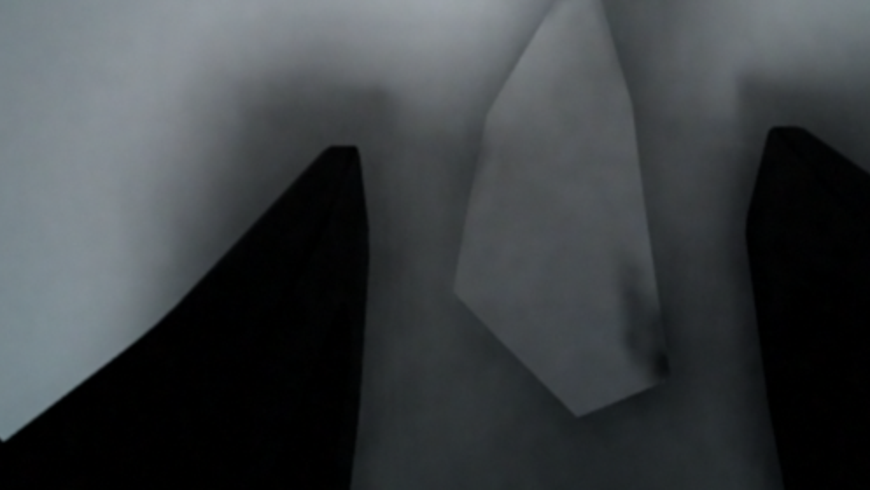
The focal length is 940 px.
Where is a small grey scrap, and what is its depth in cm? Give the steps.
Location: (545, 223)
Edge pixels: (469, 200), (640, 176)
Apparent size = √((640 − 469)² + (200 − 176)²) = 173 px
Actual size ≈ 1.9 cm
Distance = focal length × actual size ÷ apparent size = 940 × 1.9 ÷ 173 = 10.3 cm
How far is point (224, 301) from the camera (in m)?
0.061
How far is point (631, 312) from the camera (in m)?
0.098
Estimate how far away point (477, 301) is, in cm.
10.2
